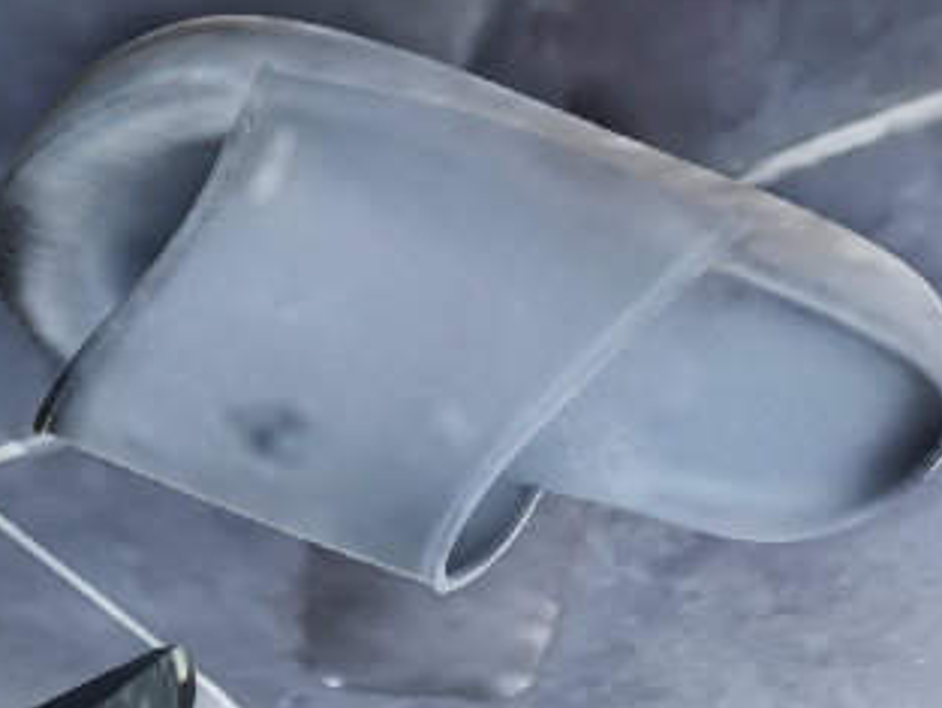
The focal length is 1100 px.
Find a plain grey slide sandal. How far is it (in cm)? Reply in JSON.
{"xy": [537, 314], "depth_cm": 22.4}
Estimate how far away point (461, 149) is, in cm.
21.8
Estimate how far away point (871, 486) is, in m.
0.30
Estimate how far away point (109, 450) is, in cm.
22.7
